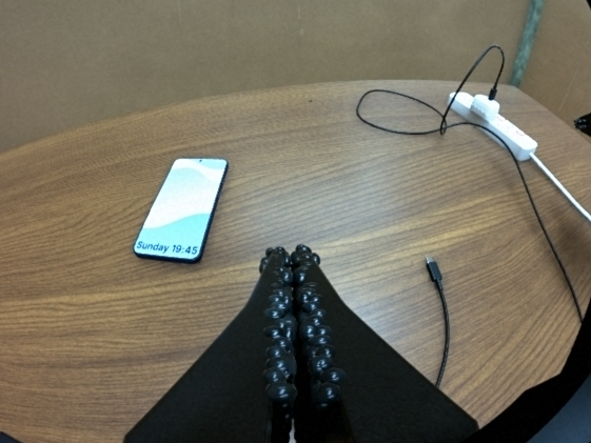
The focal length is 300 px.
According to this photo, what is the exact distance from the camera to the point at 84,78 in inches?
15.71

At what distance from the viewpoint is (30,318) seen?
8.30 inches

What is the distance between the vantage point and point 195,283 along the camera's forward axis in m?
0.262

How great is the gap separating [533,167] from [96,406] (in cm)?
67.7

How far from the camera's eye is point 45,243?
10.80 inches

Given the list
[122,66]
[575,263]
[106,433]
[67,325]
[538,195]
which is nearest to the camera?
[106,433]

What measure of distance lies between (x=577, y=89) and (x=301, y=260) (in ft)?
3.126

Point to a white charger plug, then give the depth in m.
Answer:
[487,105], 0.436 m

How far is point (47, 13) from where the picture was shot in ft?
0.933

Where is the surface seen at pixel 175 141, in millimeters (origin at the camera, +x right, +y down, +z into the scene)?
(-182, -119, 415)

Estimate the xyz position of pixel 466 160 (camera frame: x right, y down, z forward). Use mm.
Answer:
(268, -90, 409)

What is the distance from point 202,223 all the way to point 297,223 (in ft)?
0.326

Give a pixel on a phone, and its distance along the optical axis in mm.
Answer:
(180, 190), 330 mm

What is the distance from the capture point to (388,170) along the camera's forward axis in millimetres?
381

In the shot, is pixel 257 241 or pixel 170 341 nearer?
pixel 170 341

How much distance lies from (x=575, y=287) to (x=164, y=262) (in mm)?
480

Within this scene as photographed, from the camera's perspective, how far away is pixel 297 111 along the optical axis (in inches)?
19.01

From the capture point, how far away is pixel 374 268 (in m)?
0.280

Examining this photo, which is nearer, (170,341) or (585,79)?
(170,341)
